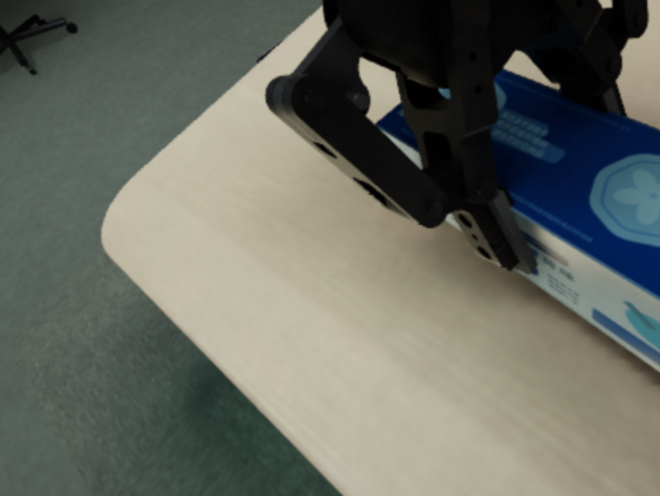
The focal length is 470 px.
distance from camera to the point at <369, 224>:
261 mm
distance from camera to the point at <630, 257>:
125 mm
distance from camera to the point at <375, 61>:
133 mm
distance from camera to the point at <493, 45>:
128 mm
